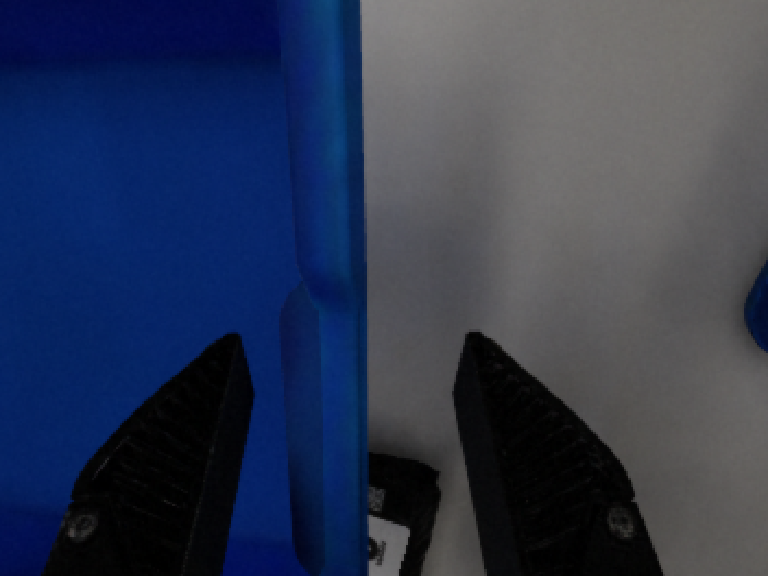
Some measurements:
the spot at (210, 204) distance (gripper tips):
8.1cm
